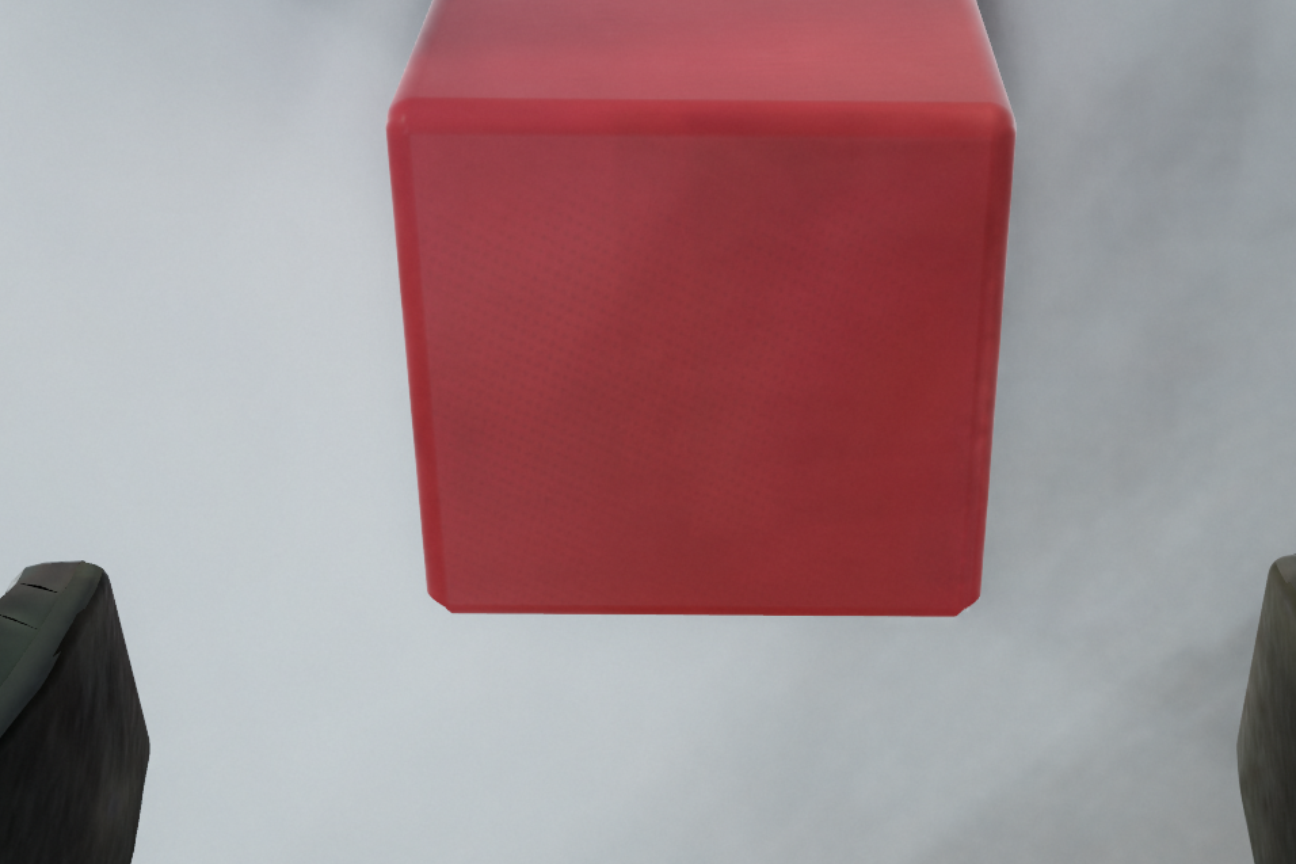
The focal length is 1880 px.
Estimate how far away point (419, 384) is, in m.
0.16
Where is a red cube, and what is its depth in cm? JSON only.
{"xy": [671, 365], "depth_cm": 15.5}
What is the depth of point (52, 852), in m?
0.12
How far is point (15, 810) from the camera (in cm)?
11.9
